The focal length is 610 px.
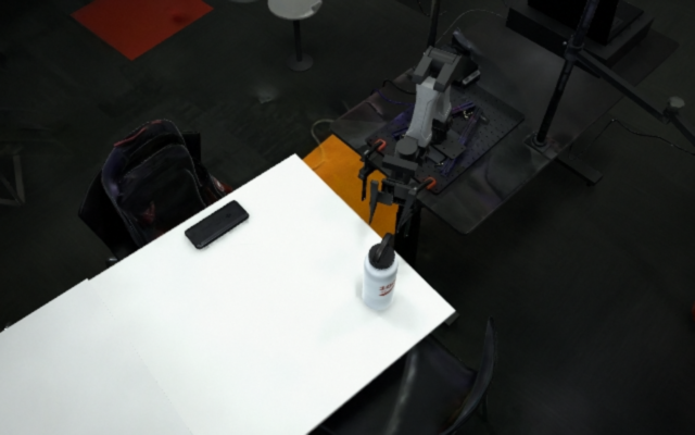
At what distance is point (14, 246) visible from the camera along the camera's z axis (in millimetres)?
2732

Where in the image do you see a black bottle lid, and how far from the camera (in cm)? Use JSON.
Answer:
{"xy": [382, 259], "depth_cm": 157.2}

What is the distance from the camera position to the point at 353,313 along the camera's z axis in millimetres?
1746

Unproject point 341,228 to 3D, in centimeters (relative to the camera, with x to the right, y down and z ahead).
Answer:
(-1.9, 3.6, 190.8)

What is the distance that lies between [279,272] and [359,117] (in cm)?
60.4

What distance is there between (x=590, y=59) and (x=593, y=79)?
572 millimetres

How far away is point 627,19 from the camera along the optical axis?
217.4 centimetres

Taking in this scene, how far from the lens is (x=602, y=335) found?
2476 mm

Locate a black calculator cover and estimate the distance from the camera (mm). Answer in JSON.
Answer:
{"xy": [203, 238], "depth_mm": 1864}

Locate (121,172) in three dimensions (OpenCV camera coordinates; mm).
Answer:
(-671, -134, 1816)

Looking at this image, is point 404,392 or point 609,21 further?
point 609,21

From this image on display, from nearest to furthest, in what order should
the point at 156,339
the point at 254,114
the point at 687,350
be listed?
the point at 156,339, the point at 687,350, the point at 254,114

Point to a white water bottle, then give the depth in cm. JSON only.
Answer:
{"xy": [378, 293], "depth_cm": 166.3}

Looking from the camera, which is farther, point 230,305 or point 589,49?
point 589,49

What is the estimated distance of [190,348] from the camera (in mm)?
1686

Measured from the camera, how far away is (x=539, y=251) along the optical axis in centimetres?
270.2

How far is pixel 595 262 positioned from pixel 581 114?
0.867 m

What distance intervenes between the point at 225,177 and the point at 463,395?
5.282ft

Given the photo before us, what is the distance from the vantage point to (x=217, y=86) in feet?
10.835

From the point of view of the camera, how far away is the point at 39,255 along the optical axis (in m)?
2.706
